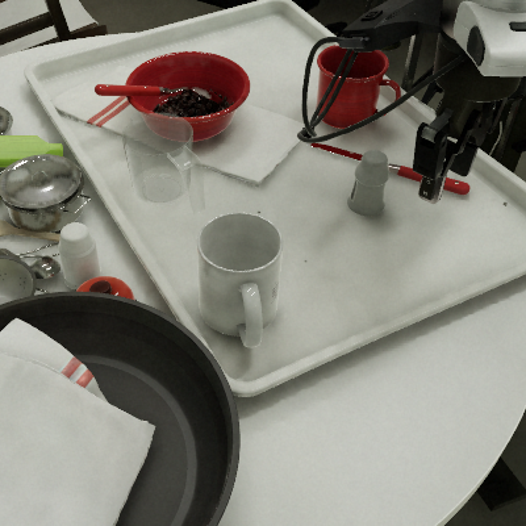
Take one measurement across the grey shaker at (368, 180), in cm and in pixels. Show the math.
Real size ~ 7.8 cm
Edge pixels: (364, 215), (373, 150)
Size in pixels = sqrt((373 - 364)**2 + (215 - 150)**2) = 66 px
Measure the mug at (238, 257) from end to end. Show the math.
Real size ~ 12.3 cm
Edge pixels: (231, 335), (243, 211)
Size in pixels = sqrt((243 - 231)**2 + (335 - 211)**2) = 125 px
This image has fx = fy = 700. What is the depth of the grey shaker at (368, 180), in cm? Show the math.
Depth = focal length * real size / size in pixels = 700 * 7.8 / 66 = 82.7 cm
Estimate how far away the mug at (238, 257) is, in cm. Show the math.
Depth = focal length * real size / size in pixels = 700 * 12.3 / 125 = 68.9 cm
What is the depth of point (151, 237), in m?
0.81
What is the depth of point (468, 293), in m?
0.70
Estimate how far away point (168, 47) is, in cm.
110.0
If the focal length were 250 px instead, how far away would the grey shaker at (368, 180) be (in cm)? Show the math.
Depth = focal length * real size / size in pixels = 250 * 7.8 / 66 = 29.5 cm
